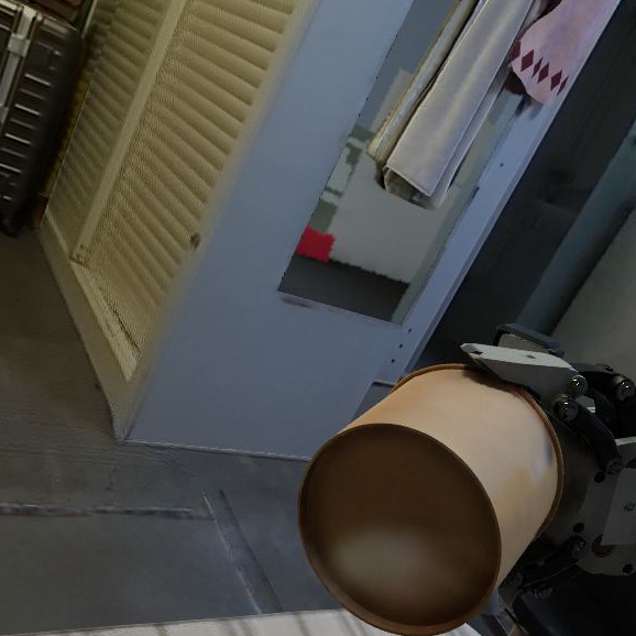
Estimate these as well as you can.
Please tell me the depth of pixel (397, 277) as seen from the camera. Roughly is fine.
164 cm
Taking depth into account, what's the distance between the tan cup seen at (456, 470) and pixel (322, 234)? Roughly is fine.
128 cm
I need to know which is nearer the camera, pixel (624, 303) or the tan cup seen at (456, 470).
the tan cup seen at (456, 470)
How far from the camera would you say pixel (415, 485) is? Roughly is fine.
23 cm
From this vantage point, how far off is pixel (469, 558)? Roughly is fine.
22 cm
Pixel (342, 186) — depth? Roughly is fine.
144 cm
